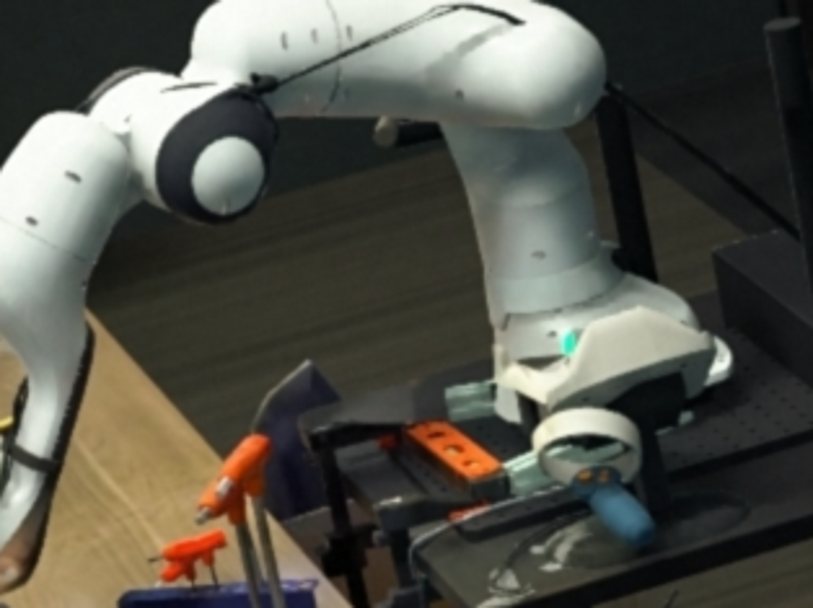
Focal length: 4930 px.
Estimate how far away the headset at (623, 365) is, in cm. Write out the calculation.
Real size ~ 18.5 cm
Endpoints: (515, 388), (716, 346)
Size in the image = sqrt((716 - 515)**2 + (388 - 346)**2) = 205 px
Distance = focal length * real size / size in the image = 4930 * 18.5 / 205 = 444.9 cm
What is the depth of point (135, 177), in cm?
427.7
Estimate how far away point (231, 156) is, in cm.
422.3
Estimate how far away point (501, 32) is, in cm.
435.2
